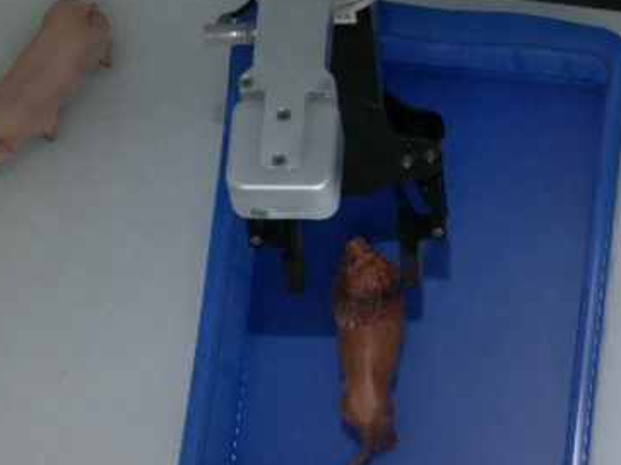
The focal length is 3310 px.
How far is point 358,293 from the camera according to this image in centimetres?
146.7

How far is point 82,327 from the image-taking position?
5.106ft

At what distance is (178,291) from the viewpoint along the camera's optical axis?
1553mm

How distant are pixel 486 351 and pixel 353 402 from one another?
8.1cm

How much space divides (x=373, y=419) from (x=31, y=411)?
0.579 feet

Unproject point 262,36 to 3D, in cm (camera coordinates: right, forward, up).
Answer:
(-1.9, 129.8, 7.7)

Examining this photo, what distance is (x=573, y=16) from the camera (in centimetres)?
155.1

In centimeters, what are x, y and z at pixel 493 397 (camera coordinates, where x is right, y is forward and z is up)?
(8.4, 152.1, -7.6)

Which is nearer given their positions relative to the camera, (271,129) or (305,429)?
(271,129)

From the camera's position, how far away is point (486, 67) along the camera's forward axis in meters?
1.537

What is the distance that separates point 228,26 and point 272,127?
126mm

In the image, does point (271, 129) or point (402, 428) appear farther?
point (402, 428)

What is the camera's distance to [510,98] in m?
1.545

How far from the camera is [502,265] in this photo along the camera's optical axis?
60.29 inches

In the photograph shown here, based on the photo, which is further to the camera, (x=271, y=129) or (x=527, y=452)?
(x=527, y=452)

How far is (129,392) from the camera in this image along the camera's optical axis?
154.8 cm

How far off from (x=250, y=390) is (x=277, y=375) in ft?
0.048
